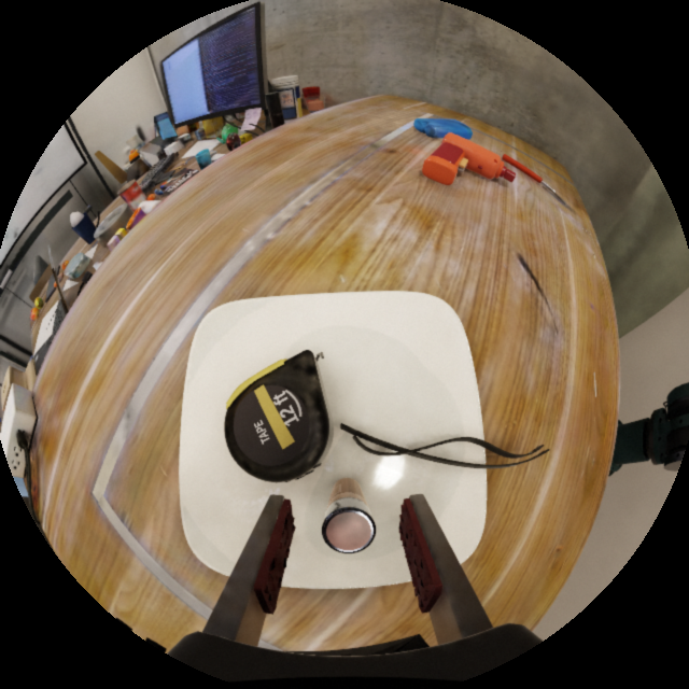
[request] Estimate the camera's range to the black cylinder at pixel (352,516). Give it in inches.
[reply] 2.7 inches
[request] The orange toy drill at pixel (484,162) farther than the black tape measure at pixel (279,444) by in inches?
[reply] 6.2 inches
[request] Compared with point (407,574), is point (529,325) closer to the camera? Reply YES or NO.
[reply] NO
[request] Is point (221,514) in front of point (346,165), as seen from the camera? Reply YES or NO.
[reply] YES
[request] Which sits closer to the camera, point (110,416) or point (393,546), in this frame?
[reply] Point (393,546)
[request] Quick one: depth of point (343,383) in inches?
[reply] 6.5 inches
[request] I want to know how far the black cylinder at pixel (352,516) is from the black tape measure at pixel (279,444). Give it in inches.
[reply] 2.3 inches
